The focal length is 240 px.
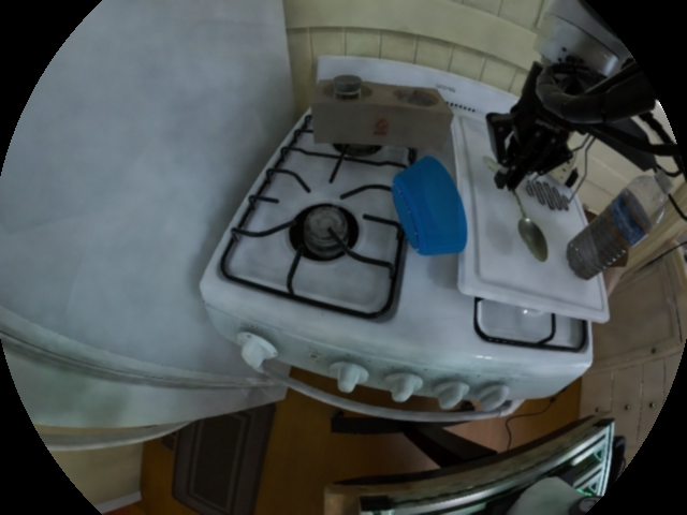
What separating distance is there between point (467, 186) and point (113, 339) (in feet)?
1.612

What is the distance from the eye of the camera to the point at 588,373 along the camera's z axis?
2.789 ft

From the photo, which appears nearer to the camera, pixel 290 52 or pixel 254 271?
pixel 254 271

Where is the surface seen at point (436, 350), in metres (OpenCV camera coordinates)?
(0.104, 0.104, 0.244)

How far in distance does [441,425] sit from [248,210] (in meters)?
1.048

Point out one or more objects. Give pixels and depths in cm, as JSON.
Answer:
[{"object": "water bottle", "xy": [589, 251], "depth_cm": 19.5}, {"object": "metal spoon", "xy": [540, 253], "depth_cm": 20.8}, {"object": "cardboard box", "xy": [359, 117], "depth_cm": 32.3}]

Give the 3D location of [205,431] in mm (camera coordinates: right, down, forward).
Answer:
(-705, 892, 875)

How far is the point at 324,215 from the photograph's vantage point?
13.49 inches

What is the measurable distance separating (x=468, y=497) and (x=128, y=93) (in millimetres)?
606

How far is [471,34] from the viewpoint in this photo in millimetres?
309

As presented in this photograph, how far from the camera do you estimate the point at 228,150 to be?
33.8cm

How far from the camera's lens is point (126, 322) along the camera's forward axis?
196 mm

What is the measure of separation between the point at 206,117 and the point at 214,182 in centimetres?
10.3

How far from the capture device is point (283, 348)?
1.004 ft

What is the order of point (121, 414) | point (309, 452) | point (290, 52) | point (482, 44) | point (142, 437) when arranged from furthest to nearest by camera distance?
point (309, 452) > point (290, 52) > point (482, 44) > point (142, 437) > point (121, 414)

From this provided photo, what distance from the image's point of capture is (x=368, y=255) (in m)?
0.329

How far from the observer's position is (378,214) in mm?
363

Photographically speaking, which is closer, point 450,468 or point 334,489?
point 334,489
